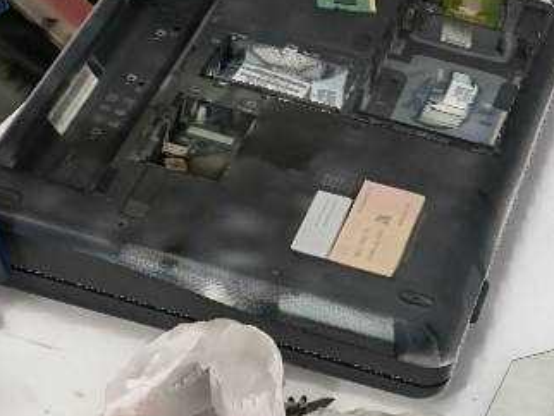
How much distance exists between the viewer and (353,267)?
3.416 feet

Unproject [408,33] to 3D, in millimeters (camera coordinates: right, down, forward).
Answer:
(66, -88, 1237)

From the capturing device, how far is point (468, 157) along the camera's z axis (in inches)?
44.31

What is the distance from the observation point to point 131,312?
1.041 meters

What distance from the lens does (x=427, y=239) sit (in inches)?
41.97

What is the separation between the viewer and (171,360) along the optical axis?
3.201 ft

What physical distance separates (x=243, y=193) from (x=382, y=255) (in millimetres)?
70

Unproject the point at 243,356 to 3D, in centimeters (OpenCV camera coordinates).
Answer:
(-1.3, 5.9, 97.2)

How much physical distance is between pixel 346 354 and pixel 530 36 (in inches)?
10.79

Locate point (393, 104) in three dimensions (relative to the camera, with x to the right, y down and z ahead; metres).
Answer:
(0.056, -0.050, 1.179)

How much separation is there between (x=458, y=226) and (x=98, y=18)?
22.4 cm

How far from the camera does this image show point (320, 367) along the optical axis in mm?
1029

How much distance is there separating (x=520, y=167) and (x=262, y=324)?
18.3cm

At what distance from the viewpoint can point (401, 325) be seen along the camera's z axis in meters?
1.015

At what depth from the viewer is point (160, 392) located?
0.967m

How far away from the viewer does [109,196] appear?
3.470 feet
